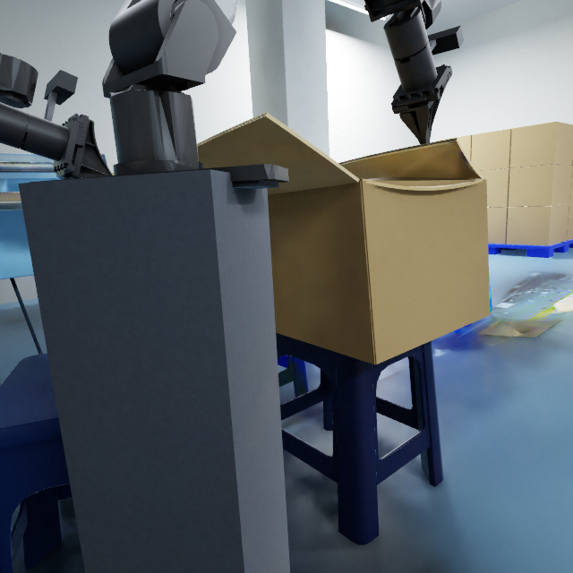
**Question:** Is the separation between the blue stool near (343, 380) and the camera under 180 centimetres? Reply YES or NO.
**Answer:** YES

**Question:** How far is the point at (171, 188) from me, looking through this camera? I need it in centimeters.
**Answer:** 27.0 centimetres

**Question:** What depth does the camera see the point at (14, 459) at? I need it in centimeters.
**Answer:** 50.9 centimetres

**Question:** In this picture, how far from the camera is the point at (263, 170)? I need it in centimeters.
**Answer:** 29.2 centimetres

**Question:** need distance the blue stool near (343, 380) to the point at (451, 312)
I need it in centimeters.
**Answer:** 23.3 centimetres

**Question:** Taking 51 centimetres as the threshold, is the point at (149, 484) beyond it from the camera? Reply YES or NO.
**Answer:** NO

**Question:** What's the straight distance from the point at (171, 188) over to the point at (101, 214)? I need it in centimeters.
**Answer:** 5.4 centimetres

